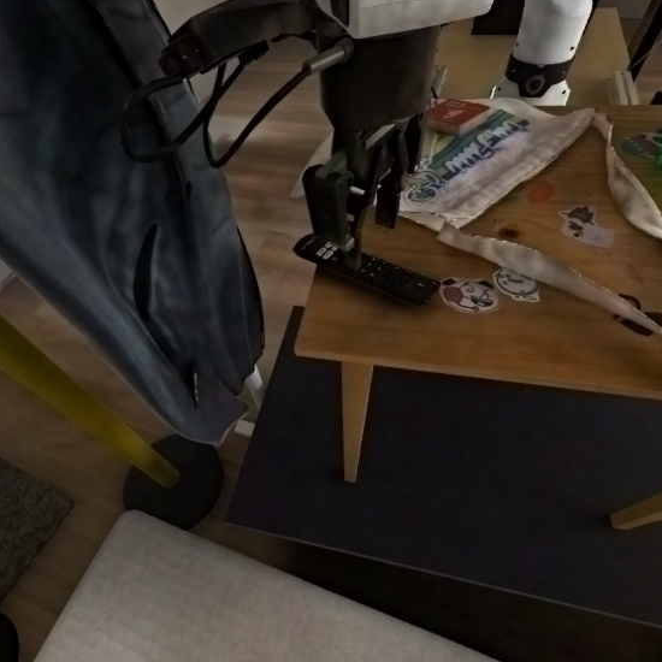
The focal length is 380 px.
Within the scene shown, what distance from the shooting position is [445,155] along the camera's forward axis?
1.757 ft

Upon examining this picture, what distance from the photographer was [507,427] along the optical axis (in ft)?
2.764

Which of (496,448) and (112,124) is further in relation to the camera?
(496,448)

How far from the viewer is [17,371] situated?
0.599 m

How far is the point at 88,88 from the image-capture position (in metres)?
0.279

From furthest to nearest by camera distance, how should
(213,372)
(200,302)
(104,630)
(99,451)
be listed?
(99,451)
(104,630)
(213,372)
(200,302)

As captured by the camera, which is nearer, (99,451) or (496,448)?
(496,448)

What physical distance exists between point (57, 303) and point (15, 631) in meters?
1.234

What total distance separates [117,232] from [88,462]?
4.008 feet

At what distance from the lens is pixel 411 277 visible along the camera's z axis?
37.5 cm

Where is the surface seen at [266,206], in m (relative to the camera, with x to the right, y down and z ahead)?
(-0.375, -0.692, 2.165)

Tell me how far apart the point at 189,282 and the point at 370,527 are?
1.893 ft

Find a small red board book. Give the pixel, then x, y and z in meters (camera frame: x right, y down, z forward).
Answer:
(465, 117), at (0.182, -0.292, 0.557)

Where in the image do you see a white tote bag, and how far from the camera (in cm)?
(443, 205), 46.4 cm

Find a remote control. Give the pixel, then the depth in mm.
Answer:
(412,285), 368 mm

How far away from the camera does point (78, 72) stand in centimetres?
27.2

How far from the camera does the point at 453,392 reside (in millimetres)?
900

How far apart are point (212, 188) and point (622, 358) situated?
416 mm

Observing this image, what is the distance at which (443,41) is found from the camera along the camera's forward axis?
4.760ft

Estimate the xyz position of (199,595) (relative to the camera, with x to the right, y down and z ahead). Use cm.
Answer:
(-24.3, 48.6, 64.4)
